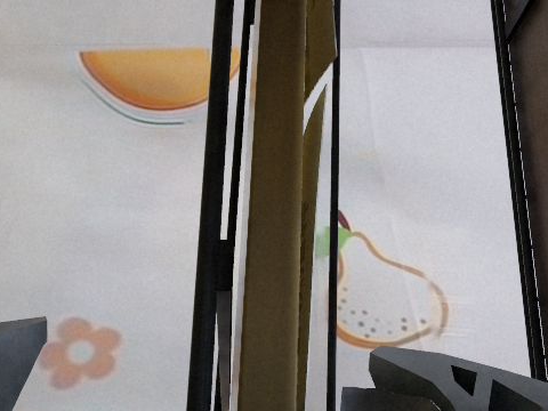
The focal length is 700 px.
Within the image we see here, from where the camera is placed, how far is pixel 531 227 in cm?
33.7

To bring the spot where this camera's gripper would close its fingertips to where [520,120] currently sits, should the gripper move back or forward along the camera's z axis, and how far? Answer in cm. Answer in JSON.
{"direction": "forward", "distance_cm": 23.7}

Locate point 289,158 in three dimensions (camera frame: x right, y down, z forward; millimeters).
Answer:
(3, -9, 130)

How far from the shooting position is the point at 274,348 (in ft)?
0.377

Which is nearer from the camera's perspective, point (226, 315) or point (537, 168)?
point (226, 315)

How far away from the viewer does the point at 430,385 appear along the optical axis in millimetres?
97

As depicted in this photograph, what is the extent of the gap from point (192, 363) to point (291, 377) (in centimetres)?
1.8

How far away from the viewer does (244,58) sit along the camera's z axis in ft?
1.164

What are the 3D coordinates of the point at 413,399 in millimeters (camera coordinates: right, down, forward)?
(19, 26, 95)

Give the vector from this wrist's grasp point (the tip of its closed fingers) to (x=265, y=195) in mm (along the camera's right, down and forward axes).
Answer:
(11, -32, 5)

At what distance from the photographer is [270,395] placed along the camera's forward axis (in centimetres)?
11.2

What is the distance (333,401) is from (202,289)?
0.189 m

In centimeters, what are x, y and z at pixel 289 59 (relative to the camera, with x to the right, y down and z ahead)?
(0.3, -2.9, 13.8)

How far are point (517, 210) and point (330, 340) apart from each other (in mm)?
113

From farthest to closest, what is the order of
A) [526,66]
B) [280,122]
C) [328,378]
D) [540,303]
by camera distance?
[526,66]
[540,303]
[328,378]
[280,122]

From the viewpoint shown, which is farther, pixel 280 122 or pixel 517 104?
pixel 517 104

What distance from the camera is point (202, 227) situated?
12.9 centimetres

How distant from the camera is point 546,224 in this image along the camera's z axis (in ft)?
1.053

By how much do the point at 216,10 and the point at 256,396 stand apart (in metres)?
0.082

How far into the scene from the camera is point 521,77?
36.0 cm

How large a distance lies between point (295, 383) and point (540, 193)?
0.249 meters

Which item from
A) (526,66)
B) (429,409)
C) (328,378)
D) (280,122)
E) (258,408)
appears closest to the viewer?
(429,409)

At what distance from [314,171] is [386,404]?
0.045 meters

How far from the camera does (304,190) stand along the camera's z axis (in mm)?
138

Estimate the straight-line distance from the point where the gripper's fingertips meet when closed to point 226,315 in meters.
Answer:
0.020

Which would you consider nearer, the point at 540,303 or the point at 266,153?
the point at 266,153

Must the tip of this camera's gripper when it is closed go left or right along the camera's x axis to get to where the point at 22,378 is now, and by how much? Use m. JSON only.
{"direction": "left", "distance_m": 0.029}
